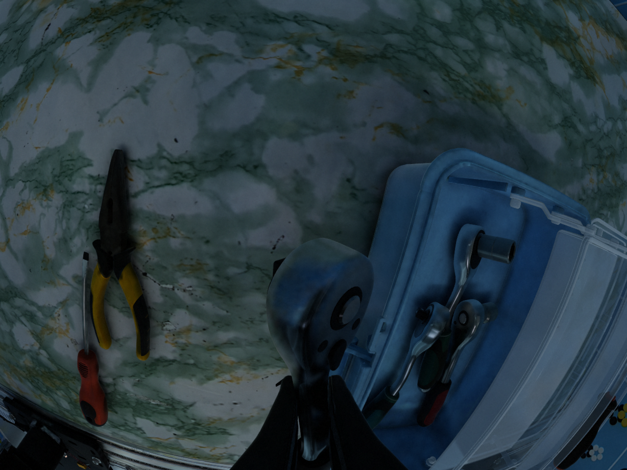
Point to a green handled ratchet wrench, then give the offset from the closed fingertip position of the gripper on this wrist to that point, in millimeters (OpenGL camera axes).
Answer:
(420, 337), offset (79, -20, -98)

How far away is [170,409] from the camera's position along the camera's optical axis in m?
0.221

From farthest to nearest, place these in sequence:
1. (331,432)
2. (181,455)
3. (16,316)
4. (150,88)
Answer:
(181,455) → (16,316) → (150,88) → (331,432)

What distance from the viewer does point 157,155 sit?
166mm

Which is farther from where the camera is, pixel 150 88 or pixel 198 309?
pixel 198 309

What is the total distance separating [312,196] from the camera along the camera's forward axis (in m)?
0.183

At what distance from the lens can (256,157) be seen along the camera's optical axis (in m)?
0.174

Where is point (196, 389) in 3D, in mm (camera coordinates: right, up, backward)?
(-106, -140, -216)

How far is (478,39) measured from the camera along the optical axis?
0.534 ft

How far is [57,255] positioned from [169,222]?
0.399 ft

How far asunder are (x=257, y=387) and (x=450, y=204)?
21.6 cm

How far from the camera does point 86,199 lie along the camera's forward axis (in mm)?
166

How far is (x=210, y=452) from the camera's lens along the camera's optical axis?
243mm

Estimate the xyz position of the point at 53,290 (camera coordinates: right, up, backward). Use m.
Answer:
(-0.237, -0.051, -0.179)

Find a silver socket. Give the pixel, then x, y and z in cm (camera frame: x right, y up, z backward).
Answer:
[494,251], at (12.1, -1.1, -16.4)

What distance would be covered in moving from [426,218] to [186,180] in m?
0.146

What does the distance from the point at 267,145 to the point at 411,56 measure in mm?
120

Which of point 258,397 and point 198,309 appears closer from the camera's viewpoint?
point 198,309

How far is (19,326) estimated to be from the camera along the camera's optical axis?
7.22 inches
